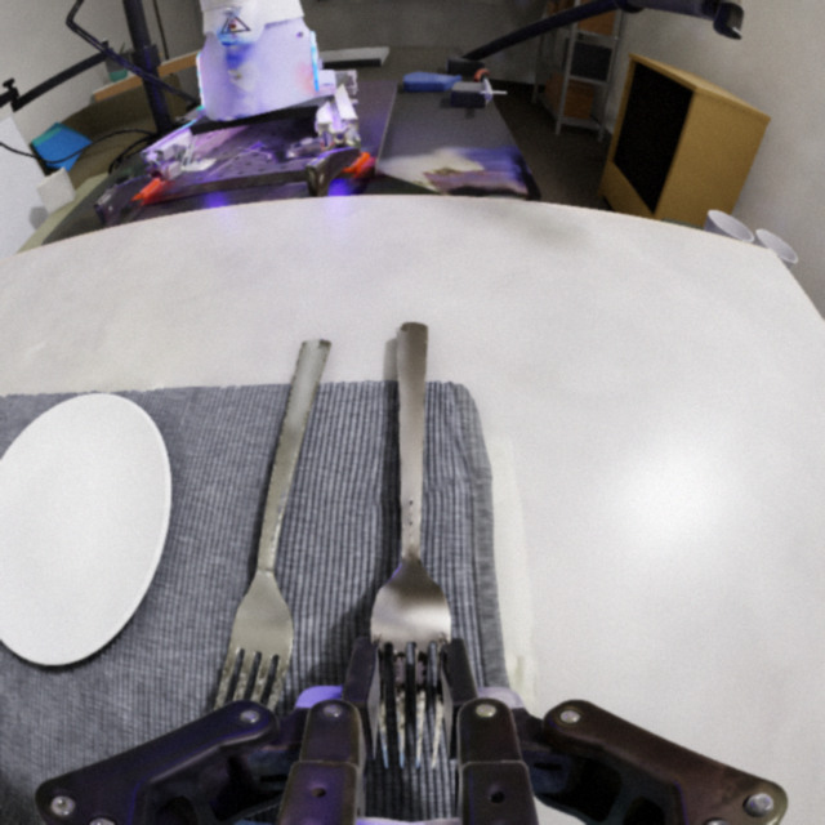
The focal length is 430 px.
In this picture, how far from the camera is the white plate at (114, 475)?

approximately 167 mm

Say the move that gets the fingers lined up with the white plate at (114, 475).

141 mm to the left, then 52 mm up

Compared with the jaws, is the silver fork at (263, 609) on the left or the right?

left

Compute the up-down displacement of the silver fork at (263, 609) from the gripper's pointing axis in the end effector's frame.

8 mm up

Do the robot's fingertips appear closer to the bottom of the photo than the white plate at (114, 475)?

yes

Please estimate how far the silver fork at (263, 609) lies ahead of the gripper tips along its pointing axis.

approximately 18 mm

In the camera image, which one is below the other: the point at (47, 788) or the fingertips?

the point at (47, 788)

